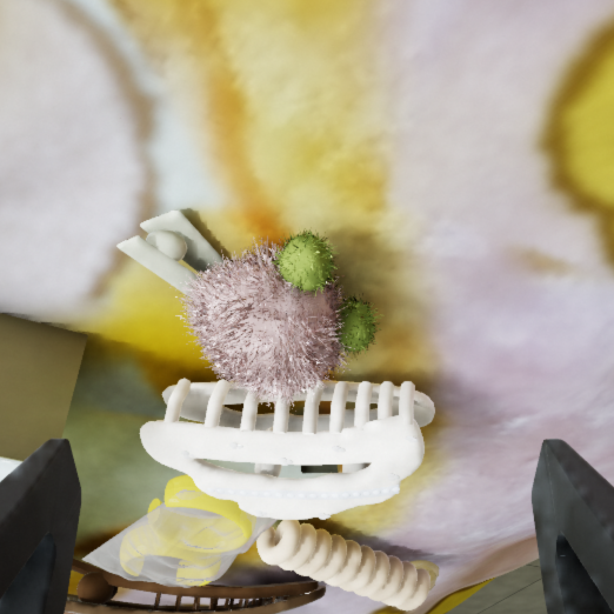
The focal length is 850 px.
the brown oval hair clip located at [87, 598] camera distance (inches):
12
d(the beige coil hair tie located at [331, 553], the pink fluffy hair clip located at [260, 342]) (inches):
5
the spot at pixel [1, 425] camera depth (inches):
8
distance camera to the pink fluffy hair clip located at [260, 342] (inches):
7
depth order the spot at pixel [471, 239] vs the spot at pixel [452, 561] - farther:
spot at pixel [452, 561]
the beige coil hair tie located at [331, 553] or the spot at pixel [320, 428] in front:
spot at pixel [320, 428]
